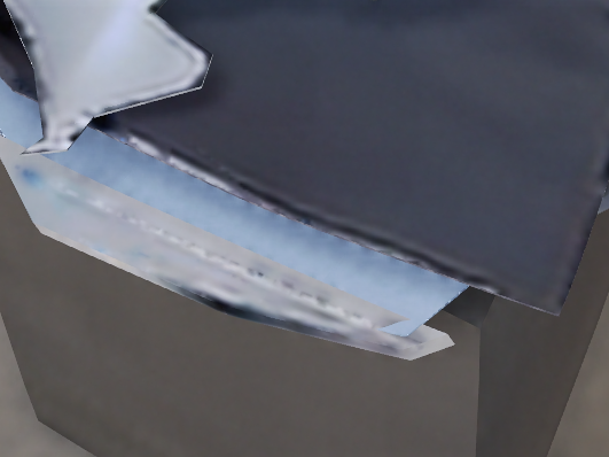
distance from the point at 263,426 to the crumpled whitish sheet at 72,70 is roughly 154 millimeters
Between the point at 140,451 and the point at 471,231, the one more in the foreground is the point at 471,231.
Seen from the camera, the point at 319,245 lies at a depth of 475 millimeters.
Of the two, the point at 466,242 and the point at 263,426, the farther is the point at 263,426.
